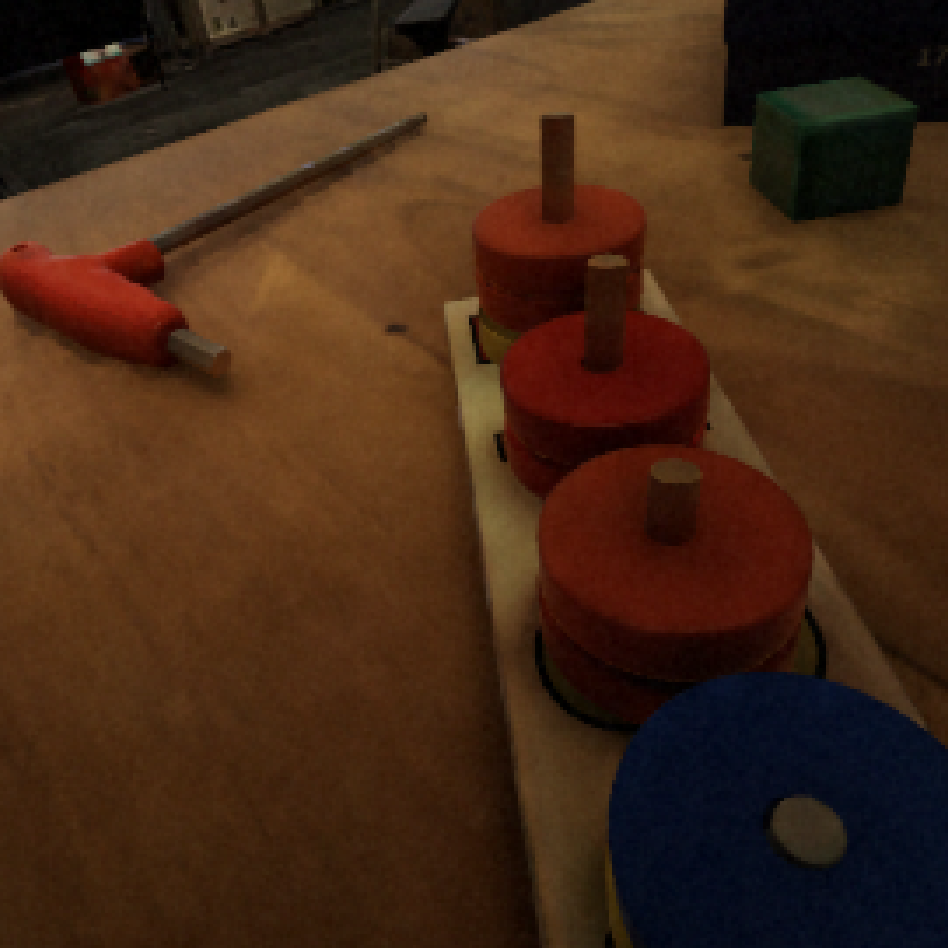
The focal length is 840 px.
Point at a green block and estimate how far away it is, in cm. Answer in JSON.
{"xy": [862, 155], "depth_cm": 23.9}
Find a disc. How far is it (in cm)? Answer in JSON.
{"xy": [718, 627], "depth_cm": 10.1}
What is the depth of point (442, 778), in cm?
12.5
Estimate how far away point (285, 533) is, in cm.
17.2
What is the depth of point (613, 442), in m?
0.135
